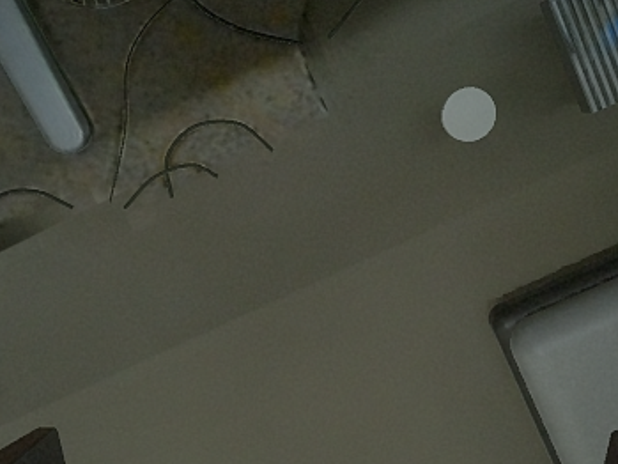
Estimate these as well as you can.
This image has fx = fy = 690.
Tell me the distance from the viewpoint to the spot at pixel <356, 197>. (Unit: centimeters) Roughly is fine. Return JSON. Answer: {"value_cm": 107}
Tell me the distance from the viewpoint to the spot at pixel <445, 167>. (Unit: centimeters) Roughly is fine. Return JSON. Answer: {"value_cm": 105}
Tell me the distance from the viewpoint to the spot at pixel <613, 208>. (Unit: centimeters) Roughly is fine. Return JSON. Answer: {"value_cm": 105}
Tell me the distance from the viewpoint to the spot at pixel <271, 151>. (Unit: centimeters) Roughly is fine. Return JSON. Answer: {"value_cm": 105}
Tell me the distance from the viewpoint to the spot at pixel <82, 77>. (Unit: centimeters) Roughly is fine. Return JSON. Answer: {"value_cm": 105}
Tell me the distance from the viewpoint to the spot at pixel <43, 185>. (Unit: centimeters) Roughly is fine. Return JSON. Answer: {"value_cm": 108}
